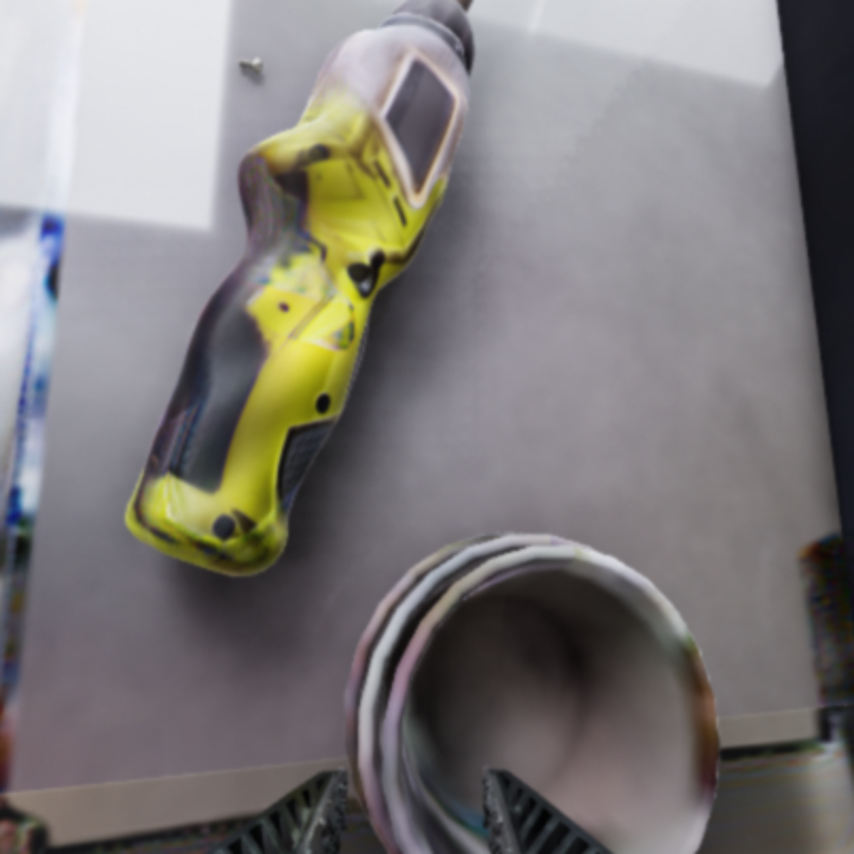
finger alignment to the yellow power drill @ (346, 212) (cm; positive means left and up):
+2.5, +10.0
sideways offset of pixel (458, 617) from fingertips (cm; positive means left):
-0.9
the yellow power drill @ (346, 212) ahead of fingertips along the tool axis (cm):
10.8
forward reach from fingertips to pixel (458, 617) (cm):
7.0
